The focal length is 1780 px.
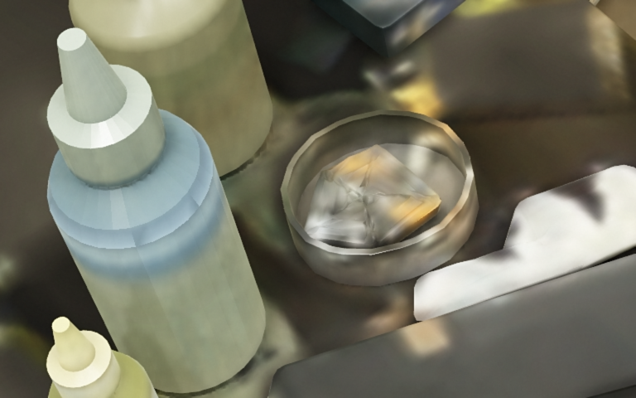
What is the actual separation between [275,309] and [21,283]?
12.1cm

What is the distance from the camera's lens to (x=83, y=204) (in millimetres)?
668

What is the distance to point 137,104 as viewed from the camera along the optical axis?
648 millimetres

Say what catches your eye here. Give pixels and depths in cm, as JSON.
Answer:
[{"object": "pale green bottle", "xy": [172, 236], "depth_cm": 67.2}]

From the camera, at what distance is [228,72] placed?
781 mm

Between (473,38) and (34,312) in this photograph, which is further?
(473,38)

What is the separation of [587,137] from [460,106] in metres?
0.06

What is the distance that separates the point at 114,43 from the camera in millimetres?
751

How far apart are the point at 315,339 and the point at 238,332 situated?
0.04 m

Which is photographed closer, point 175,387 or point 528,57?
point 175,387

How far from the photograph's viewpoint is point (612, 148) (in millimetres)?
800

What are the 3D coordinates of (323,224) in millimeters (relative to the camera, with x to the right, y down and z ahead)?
(2, 11, 777)

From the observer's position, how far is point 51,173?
2.248ft

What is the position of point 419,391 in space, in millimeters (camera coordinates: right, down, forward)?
(41, 77, 717)

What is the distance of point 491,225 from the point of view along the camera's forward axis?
78.6 centimetres

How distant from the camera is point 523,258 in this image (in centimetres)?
76.0

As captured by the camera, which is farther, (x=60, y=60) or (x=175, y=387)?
(x=175, y=387)

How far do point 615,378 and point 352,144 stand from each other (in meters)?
0.18
